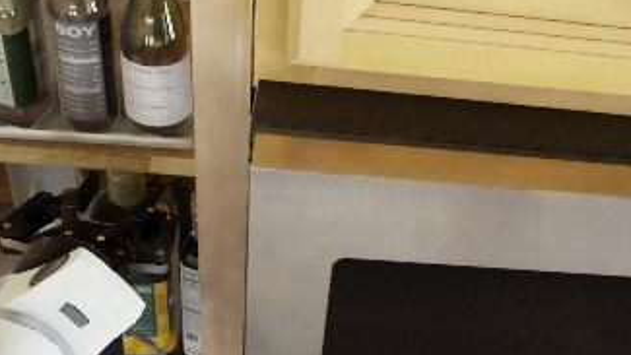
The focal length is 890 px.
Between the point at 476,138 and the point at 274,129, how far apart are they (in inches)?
5.74

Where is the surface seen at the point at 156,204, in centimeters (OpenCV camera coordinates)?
(-13.6, 2.4, 82.2)

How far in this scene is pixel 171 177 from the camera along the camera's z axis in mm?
945

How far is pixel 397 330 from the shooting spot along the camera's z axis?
2.351ft

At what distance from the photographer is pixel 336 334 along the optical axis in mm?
723

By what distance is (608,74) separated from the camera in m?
0.630

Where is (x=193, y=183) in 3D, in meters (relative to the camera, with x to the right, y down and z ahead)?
(-0.122, 0.006, 0.955)

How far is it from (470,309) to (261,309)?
16.3cm

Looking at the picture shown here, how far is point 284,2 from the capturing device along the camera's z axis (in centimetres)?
63.4

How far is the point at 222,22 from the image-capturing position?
652mm

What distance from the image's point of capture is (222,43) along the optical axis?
664mm

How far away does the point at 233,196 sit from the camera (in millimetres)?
767

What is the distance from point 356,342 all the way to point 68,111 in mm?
300

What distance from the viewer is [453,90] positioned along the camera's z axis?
26.59 inches

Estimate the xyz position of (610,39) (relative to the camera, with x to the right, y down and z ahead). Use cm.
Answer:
(21.3, -10.0, 61.6)
